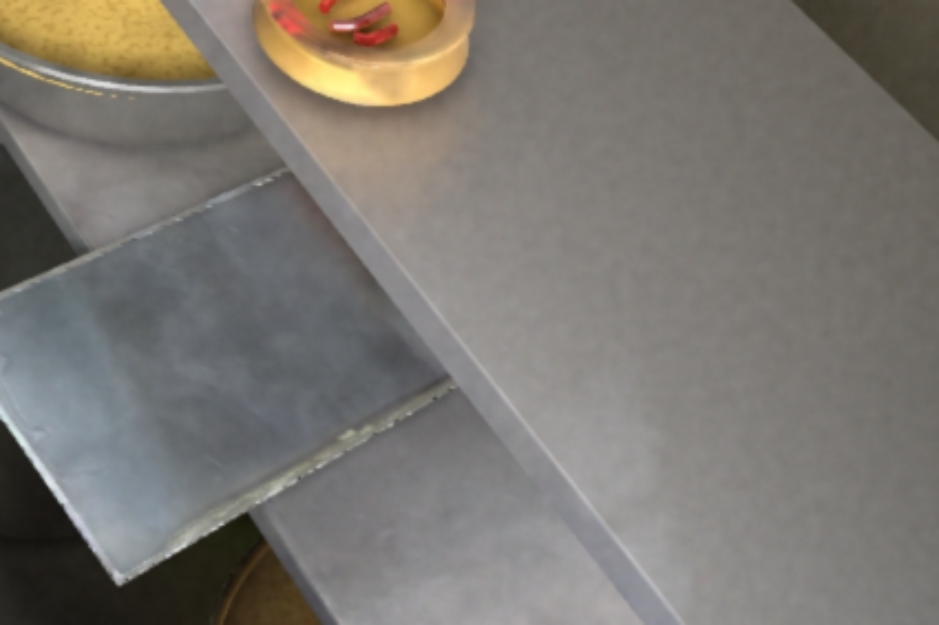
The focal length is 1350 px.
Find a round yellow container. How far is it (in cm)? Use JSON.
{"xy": [447, 5], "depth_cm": 92.6}
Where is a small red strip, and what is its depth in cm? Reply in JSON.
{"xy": [370, 18], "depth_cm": 94.3}
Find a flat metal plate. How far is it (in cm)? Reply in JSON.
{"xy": [177, 407], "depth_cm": 123.6}
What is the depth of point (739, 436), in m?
0.819
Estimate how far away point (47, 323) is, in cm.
125.7
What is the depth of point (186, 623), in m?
1.968
